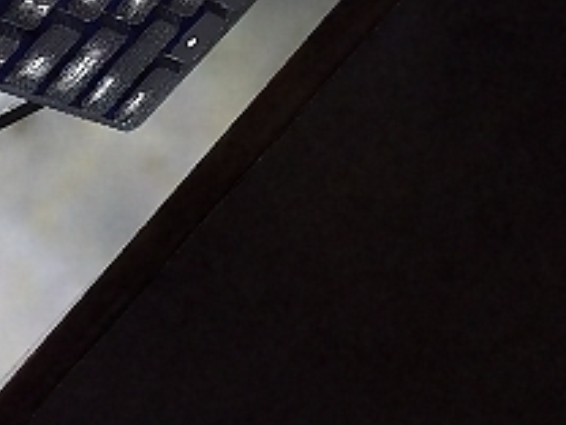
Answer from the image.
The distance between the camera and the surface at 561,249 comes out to 39.3 centimetres.
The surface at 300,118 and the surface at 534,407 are 11.5 centimetres apart.
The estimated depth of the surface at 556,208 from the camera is 39.1 centimetres.
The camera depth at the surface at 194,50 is 41.8 centimetres.
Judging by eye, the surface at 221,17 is 41.4 centimetres from the camera.
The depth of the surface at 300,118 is 40.4 centimetres.
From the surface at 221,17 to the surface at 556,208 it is 12.1 centimetres.
